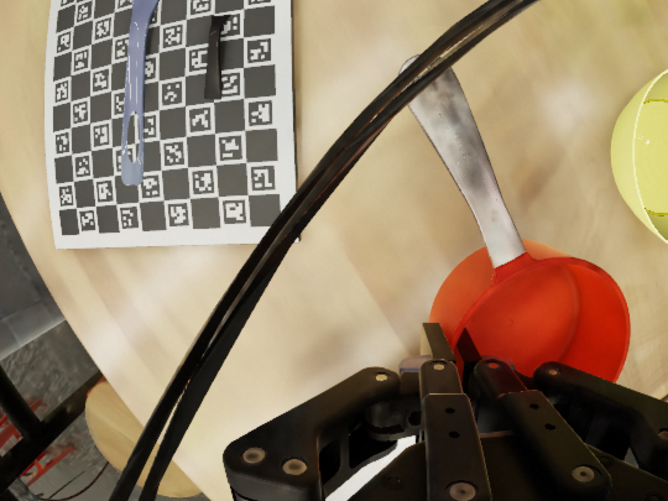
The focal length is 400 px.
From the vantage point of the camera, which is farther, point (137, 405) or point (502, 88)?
point (137, 405)

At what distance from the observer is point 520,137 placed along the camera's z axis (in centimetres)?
22.6

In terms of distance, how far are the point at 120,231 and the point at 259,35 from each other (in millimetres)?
162

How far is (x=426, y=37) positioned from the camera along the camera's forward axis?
8.59 inches

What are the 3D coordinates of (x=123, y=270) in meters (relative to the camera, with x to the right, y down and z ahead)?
(-0.158, 0.015, 0.272)

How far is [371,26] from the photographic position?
0.722 feet

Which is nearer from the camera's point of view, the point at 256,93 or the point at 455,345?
the point at 455,345

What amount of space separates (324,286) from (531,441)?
7.57 inches

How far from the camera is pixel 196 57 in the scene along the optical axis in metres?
0.226

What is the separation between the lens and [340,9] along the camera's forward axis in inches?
8.62

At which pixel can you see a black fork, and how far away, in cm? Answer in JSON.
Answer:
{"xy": [214, 73], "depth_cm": 22.4}

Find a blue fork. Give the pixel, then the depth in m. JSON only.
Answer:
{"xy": [140, 8], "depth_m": 0.218}

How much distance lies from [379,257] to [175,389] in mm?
194

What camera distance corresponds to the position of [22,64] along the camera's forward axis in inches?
9.58

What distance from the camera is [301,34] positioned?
0.225 m

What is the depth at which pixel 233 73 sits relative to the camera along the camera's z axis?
226 mm

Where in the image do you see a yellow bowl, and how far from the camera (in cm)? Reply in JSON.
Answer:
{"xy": [655, 141], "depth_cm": 20.6}

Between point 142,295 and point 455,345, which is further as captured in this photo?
point 142,295

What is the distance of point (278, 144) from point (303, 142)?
16 mm

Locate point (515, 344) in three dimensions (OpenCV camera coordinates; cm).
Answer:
(9.3, 4.8, 18.7)
